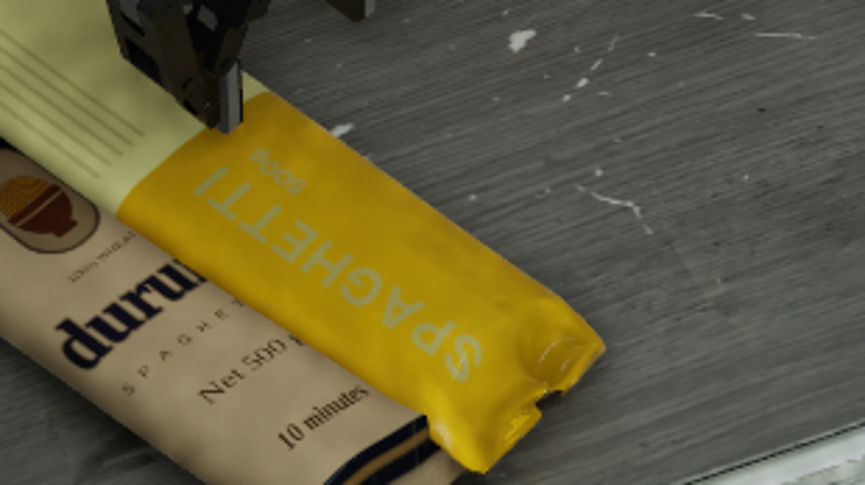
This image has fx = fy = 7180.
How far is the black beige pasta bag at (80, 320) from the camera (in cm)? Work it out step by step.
True size ≈ 5.6 cm
Edges: (45, 367), (143, 237)
Size in the image = √((143 − 45)² + (367 − 237)²) = 163 px
Distance = focal length × true size ÷ size in the image = 7180 × 5.6 ÷ 163 = 246.7 cm
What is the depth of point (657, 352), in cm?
237.1
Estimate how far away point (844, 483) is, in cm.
234.2
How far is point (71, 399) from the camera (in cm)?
237.4
